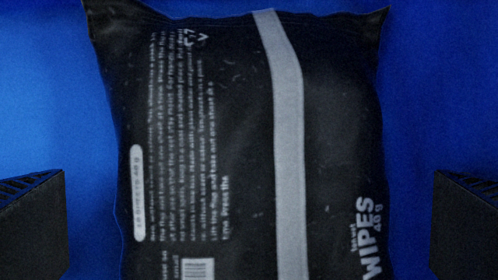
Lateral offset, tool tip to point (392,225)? right by 45 mm
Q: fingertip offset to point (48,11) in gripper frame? left by 58 mm, up by 53 mm, forward by 10 mm
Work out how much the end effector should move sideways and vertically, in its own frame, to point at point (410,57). right by 46 mm, up by 40 mm
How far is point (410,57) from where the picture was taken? 160 mm
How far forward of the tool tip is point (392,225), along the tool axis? 12 mm
